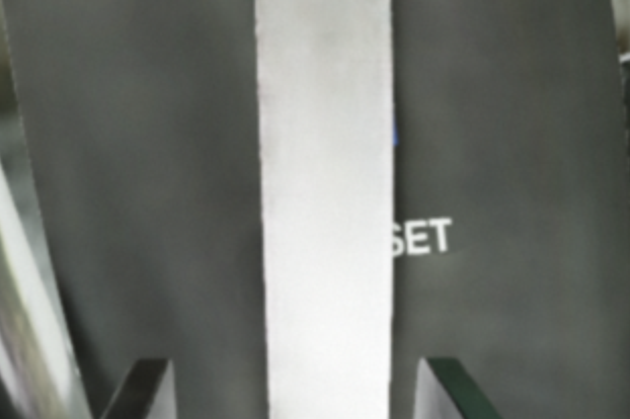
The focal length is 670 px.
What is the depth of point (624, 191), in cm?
12.7
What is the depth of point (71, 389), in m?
0.17
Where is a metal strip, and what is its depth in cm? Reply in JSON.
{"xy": [347, 243], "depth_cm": 12.9}
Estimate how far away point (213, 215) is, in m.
0.13
